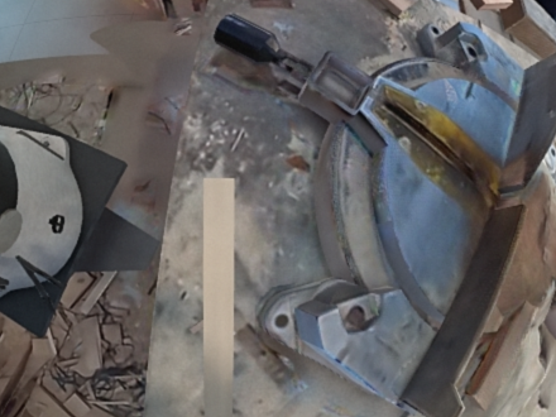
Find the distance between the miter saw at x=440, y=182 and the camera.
31 cm

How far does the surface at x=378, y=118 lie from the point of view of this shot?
30 cm

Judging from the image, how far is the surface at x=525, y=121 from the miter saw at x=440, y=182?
16 cm

